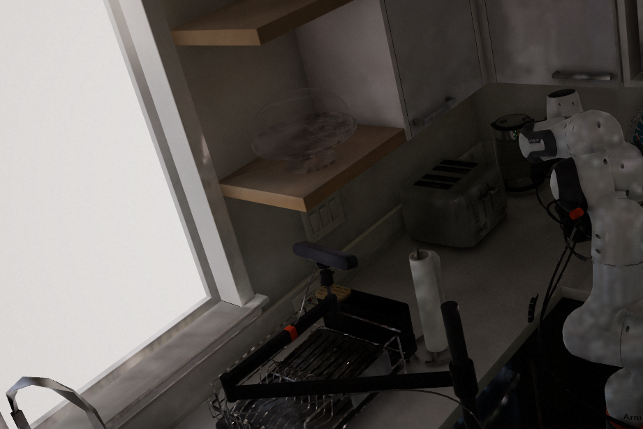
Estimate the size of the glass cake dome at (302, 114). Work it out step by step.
Physical size: about 24.5 cm
Edges: (252, 127), (346, 104)
Apparent size = sqrt((346 - 252)^2 + (127 - 104)^2) = 97 px
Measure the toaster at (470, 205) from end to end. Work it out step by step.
Physical size: about 35.8 cm
Edges: (400, 198), (508, 209)
Apparent size = sqrt((508 - 400)^2 + (209 - 198)^2) = 109 px
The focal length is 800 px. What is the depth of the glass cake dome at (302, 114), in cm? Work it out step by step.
Distance = focal length * physical size / apparent size = 800 * 24.5 / 97 = 202.1 cm
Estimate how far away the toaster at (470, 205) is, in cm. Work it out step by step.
Distance = focal length * physical size / apparent size = 800 * 35.8 / 109 = 262.8 cm
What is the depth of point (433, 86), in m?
2.251
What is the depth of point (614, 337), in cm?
156.1
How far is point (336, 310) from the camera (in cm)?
167.3
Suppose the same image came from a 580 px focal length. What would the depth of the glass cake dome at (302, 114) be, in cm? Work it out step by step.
Distance = focal length * physical size / apparent size = 580 * 24.5 / 97 = 146.5 cm
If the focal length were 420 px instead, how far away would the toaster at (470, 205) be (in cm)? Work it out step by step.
Distance = focal length * physical size / apparent size = 420 * 35.8 / 109 = 137.9 cm
